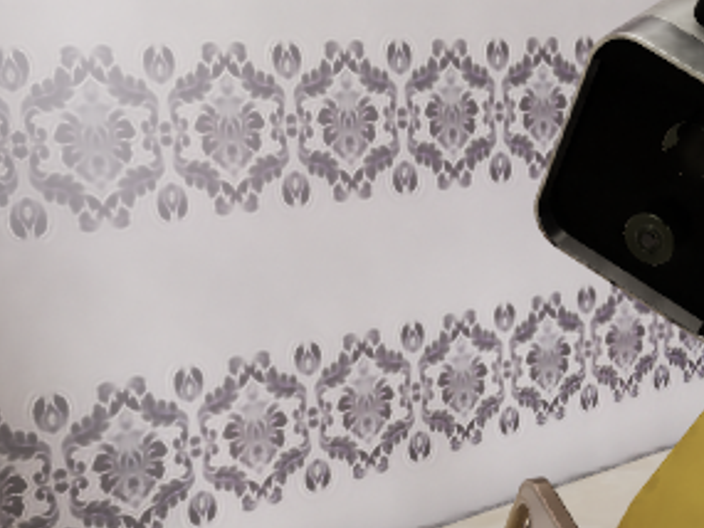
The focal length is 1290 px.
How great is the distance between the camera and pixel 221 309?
56.7 cm

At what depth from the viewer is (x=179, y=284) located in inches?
21.82

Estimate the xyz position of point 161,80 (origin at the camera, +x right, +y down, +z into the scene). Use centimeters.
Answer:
(-7.4, -7.3, 54.1)

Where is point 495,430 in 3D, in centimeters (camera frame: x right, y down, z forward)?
(7.4, 8.7, 66.6)

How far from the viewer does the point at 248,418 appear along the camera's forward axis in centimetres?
58.0

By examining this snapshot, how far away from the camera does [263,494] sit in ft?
1.929

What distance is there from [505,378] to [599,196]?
0.463 m

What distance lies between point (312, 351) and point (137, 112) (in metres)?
0.133

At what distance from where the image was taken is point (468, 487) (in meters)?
0.659

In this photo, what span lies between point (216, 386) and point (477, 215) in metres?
0.161

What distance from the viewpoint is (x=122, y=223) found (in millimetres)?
537

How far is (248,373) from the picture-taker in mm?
577

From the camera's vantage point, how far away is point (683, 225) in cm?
20.2

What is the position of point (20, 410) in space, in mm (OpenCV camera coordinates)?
(-126, 58, 521)

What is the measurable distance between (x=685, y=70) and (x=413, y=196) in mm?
434

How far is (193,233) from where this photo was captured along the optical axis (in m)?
0.556
